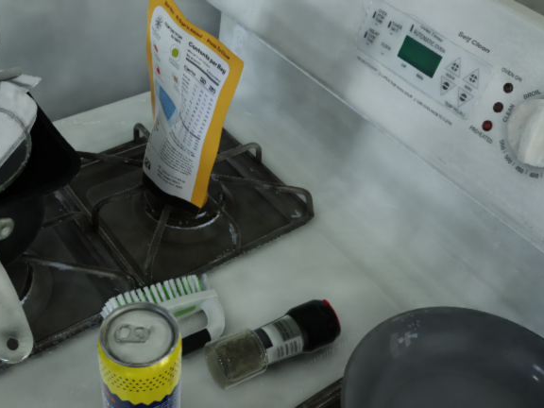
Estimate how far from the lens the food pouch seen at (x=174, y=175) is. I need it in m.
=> about 0.692 m
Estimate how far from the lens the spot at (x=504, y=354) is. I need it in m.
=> about 0.600 m
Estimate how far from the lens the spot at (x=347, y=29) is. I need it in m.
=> about 0.702 m
